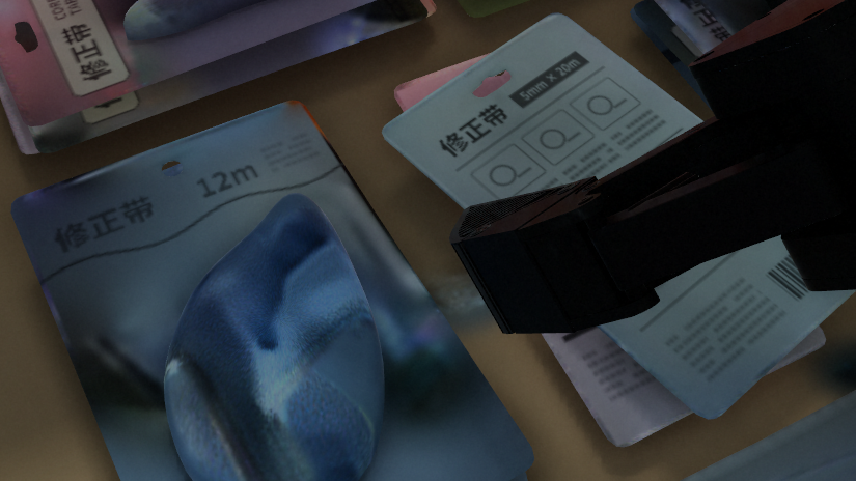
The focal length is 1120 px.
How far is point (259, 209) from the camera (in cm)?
35.9
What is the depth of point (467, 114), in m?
0.388
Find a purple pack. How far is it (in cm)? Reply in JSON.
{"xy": [100, 38], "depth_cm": 40.1}
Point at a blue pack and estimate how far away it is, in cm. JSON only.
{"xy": [150, 276], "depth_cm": 34.1}
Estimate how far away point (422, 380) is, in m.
0.322
